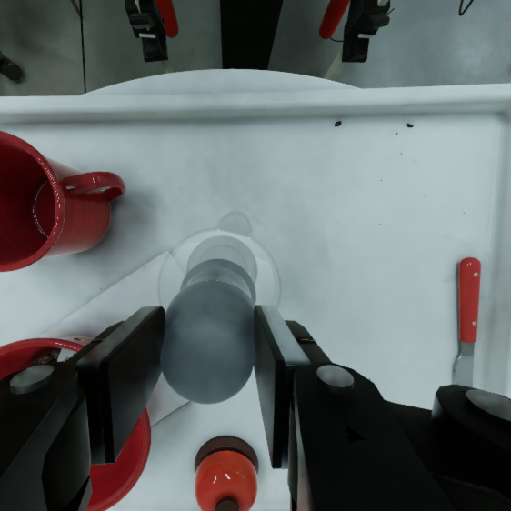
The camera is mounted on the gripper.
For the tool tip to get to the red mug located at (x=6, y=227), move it 0.183m left, 0.038m up and 0.125m forward.
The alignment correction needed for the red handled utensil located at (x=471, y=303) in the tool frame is 0.245m right and 0.036m down.
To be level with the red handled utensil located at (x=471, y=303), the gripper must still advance 0.149m.
